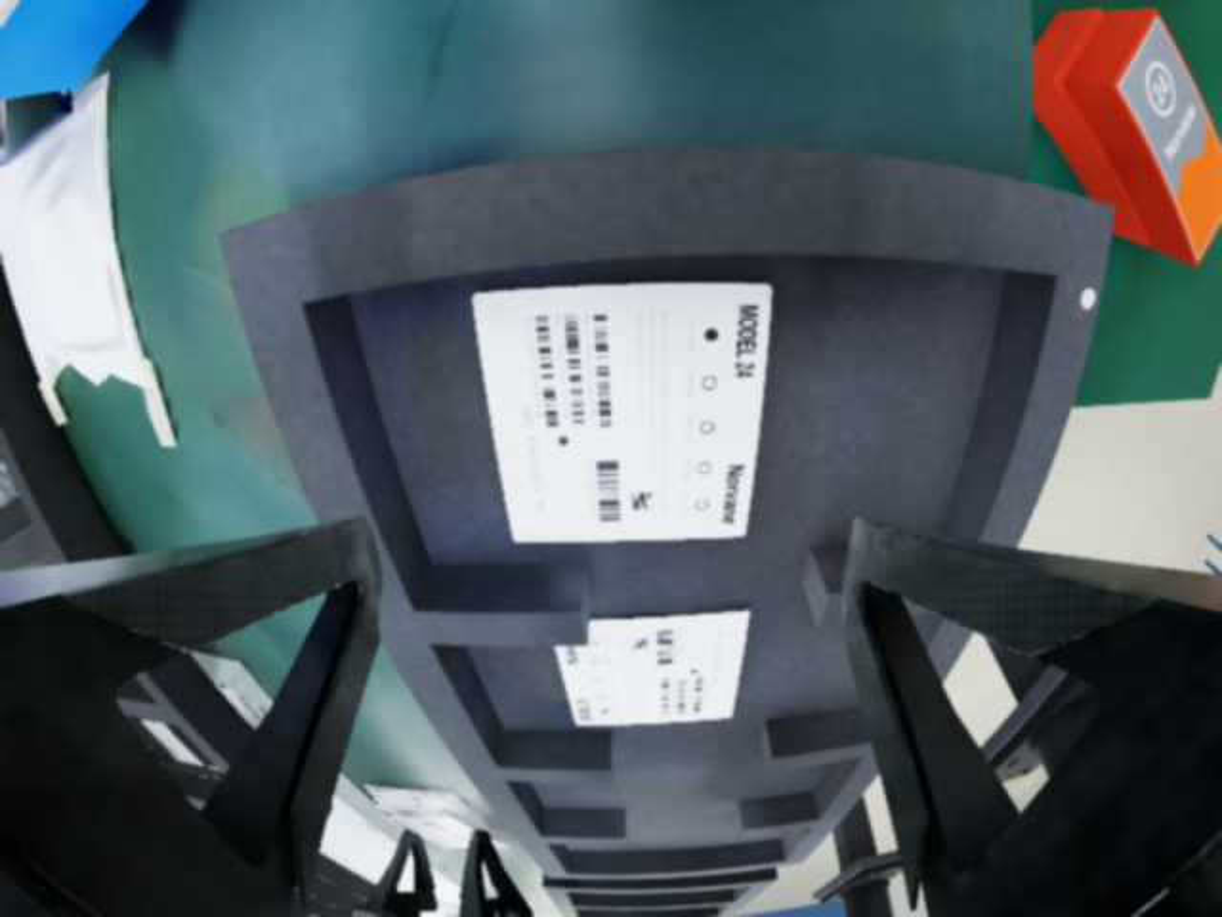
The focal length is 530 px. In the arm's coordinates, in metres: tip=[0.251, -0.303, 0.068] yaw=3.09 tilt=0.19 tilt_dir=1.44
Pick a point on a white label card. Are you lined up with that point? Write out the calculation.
White label card: pixel (697, 673)
Spot straight below the gripper: (612, 399)
Offset right in the image ≈ 0.035 m
Offset up in the image ≈ -0.120 m
Image right, in the arm's axes = (cos(yaw), sin(yaw)) = (cos(3.09), sin(3.09)) = (-0.999, 0.052)
Image up, in the arm's axes = (-sin(yaw), cos(yaw)) = (-0.052, -0.999)
Move = offset right * image right + offset up * image up = 0.035 * (-0.999, 0.052) + (-0.120) * (-0.052, -0.999) = (-0.029, 0.122) m
Goal = tip + move = (0.251, -0.303) + (-0.029, 0.122) = (0.222, -0.181) m
Length of the move = sqrt((-0.029)^2 + 0.122^2) = 0.125 m
Lined up (within 0.02 m)? 0.125 >= 0.02, so no
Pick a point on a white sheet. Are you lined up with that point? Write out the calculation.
White sheet: pixel (77, 281)
Spot straight below the gripper: (612, 399)
Offset right in the image ≈ -0.196 m
Offset up in the image ≈ 0.052 m
Image right, in the arm's axes = (cos(yaw), sin(yaw)) = (cos(3.09), sin(3.09)) = (-0.999, 0.052)
Image up, in the arm's axes = (-sin(yaw), cos(yaw)) = (-0.052, -0.999)
Move = offset right * image right + offset up * image up = -0.196 * (-0.999, 0.052) + 0.052 * (-0.052, -0.999) = (0.193, -0.062) m
Goal = tip + move = (0.251, -0.303) + (0.193, -0.062) = (0.444, -0.365) m
Length of the move = sqrt(0.193^2 + (-0.062)^2) = 0.203 m
Lined up (within 0.02 m)? 0.203 >= 0.02, so no
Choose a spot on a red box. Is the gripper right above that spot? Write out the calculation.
Red box: pixel (1108, 125)
Spot straight below the gripper: (612, 399)
Offset right in the image ≈ 0.313 m
Offset up in the image ≈ 0.141 m
Image right, in the arm's axes = (cos(yaw), sin(yaw)) = (cos(3.09), sin(3.09)) = (-0.999, 0.052)
Image up, in the arm's axes = (-sin(yaw), cos(yaw)) = (-0.052, -0.999)
Move = offset right * image right + offset up * image up = 0.313 * (-0.999, 0.052) + 0.141 * (-0.052, -0.999) = (-0.320, -0.125) m
Goal = tip + move = (0.251, -0.303) + (-0.320, -0.125) = (-0.069, -0.428) m
Length of the move = sqrt((-0.320)^2 + (-0.125)^2) = 0.344 m
Lined up (within 0.02 m)? 0.344 >= 0.02, so no
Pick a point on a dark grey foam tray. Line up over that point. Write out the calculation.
Dark grey foam tray: pixel (978, 365)
Spot straight below the gripper: (612, 399)
Offset right in the image ≈ 0.107 m
Offset up in the image ≈ 0.014 m
Image right, in the arm's axes = (cos(yaw), sin(yaw)) = (cos(3.09), sin(3.09)) = (-0.999, 0.052)
Image up, in the arm's axes = (-sin(yaw), cos(yaw)) = (-0.052, -0.999)
Move = offset right * image right + offset up * image up = 0.107 * (-0.999, 0.052) + 0.014 * (-0.052, -0.999) = (-0.108, -0.008) m
Goal = tip + move = (0.251, -0.303) + (-0.108, -0.008) = (0.143, -0.311) m
Length of the move = sqrt((-0.108)^2 + (-0.008)^2) = 0.108 m
Lined up to begin with (within 0.02 m)? 0.108 >= 0.02, so no
